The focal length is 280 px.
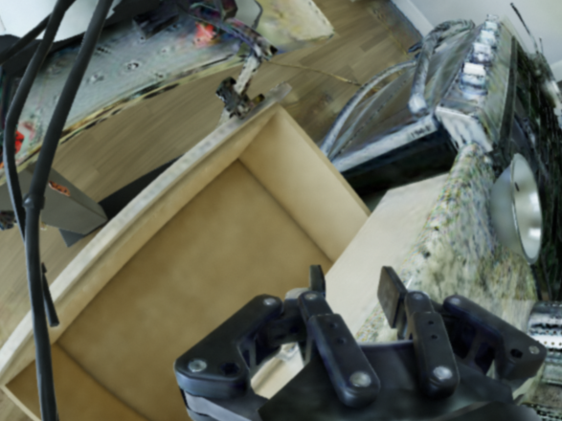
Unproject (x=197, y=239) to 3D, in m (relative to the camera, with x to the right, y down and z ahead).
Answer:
(-0.177, 0.062, 0.578)

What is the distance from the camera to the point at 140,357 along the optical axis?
48.8 cm

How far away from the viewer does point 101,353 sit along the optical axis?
454 millimetres

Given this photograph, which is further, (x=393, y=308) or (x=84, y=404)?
(x=84, y=404)

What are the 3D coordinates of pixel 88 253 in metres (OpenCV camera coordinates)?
(-0.227, 0.049, 0.276)

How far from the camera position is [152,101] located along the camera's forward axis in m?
1.020

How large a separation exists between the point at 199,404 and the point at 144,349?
1.803ft

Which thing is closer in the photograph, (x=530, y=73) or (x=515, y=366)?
(x=515, y=366)

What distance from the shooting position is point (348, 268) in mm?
345

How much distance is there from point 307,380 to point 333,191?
16.69 inches

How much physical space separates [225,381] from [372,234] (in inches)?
12.92

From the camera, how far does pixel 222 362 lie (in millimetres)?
77

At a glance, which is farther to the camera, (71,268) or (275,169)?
(275,169)

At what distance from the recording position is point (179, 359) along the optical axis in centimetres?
7.6

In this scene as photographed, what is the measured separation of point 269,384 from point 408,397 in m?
0.238

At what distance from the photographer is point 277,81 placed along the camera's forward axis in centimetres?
126.9

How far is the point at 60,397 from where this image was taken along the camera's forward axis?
0.960 ft
